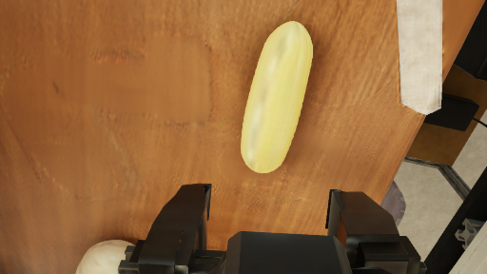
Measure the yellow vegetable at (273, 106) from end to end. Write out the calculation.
Actual span ≈ 8.7 cm
Edge pixels: (257, 172), (295, 22)
Span in pixels = √((295 - 257)² + (172 - 22)²) = 155 px
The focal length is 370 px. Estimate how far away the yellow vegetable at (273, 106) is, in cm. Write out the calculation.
Distance = focal length × actual span / span in pixels = 370 × 8.7 / 155 = 20.8 cm
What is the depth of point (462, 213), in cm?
30.1
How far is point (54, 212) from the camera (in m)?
0.275
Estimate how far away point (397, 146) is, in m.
0.240
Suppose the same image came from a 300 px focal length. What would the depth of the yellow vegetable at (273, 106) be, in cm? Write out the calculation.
Distance = focal length × actual span / span in pixels = 300 × 8.7 / 155 = 16.8 cm
